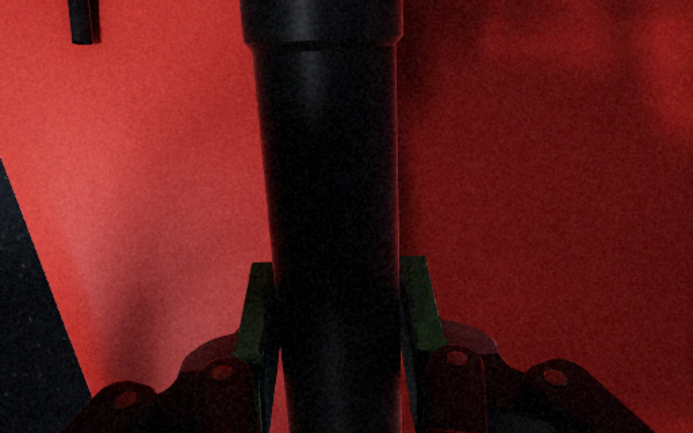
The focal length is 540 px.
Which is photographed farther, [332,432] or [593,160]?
[593,160]

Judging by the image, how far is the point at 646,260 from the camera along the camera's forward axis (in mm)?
214

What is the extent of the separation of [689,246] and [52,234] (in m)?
0.250

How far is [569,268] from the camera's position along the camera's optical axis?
0.704 feet

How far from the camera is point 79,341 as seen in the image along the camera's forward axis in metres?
0.219

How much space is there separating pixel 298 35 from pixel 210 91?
0.373 ft

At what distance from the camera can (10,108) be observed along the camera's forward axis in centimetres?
21.0

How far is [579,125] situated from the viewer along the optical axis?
0.688 ft

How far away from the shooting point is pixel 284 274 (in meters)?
0.128

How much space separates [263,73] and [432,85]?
0.109 metres

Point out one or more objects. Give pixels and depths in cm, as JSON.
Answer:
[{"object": "long thin black rod", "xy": [81, 37], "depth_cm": 20.0}]

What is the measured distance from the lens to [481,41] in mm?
207

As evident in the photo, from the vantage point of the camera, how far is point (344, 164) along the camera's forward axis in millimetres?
114

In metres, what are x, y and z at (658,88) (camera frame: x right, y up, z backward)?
(0.119, 0.049, -0.208)

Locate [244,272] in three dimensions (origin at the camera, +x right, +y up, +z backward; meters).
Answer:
(-0.040, -0.022, -0.215)

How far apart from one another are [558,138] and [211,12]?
14.1 cm

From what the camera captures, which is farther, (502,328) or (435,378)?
(502,328)

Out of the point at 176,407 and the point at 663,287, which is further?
the point at 663,287
